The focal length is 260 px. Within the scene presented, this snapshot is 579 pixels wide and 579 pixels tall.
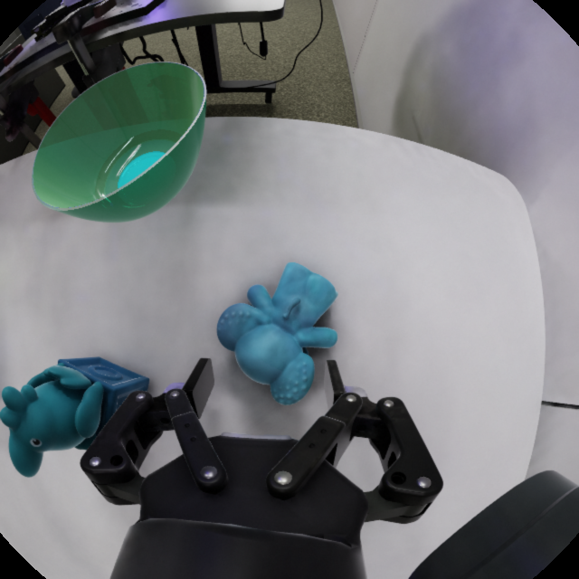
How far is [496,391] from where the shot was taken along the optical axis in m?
0.20

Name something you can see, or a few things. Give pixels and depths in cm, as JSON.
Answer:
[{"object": "light blue toy", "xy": [260, 348], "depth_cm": 15.3}, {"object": "green bowl", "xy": [155, 118], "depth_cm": 19.2}, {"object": "teal toy", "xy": [52, 396], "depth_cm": 9.0}]

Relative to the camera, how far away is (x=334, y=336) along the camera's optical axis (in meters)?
0.18

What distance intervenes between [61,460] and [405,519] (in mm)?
297

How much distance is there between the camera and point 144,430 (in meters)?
0.11

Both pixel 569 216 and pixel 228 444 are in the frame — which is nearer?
pixel 228 444

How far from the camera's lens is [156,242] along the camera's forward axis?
0.20 meters

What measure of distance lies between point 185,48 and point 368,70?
1.20 metres

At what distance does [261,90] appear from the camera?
0.90 meters

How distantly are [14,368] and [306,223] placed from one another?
345mm

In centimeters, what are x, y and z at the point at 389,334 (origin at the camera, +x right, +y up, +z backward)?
(8.1, -3.6, -19.9)

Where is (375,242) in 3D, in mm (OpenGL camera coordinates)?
(74, 41, -213)

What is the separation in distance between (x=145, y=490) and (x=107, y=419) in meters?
0.08

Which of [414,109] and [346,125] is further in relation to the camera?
[346,125]

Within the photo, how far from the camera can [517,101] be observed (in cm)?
21.6

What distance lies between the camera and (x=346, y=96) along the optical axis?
1050 mm

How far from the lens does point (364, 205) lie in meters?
0.22

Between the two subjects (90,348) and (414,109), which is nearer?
(90,348)
